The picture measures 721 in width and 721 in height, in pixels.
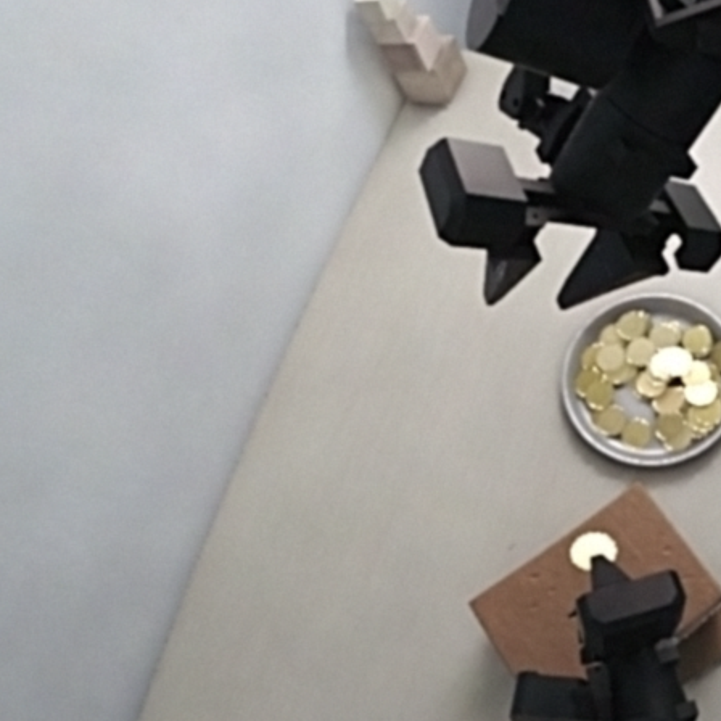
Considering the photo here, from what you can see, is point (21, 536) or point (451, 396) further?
point (451, 396)

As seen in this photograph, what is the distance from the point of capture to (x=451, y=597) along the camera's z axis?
2.290 feet

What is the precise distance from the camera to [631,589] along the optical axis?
343 mm

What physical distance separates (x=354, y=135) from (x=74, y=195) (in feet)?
1.562

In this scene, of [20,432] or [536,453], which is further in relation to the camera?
[536,453]

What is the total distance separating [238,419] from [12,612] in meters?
0.382

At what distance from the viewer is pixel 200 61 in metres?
0.670

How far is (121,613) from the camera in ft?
2.441

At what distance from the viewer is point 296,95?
81.7cm

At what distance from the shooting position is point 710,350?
67.6 cm

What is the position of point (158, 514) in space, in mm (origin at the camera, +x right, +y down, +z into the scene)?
(-244, 186, 774)

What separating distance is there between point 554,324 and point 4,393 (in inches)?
23.77

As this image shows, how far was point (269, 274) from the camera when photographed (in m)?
0.859

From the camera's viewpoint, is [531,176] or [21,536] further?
[531,176]

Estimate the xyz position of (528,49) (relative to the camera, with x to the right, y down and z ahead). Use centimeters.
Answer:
(6.7, -12.8, 24.9)

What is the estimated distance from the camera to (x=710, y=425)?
0.638m

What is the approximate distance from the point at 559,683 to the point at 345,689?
0.391m
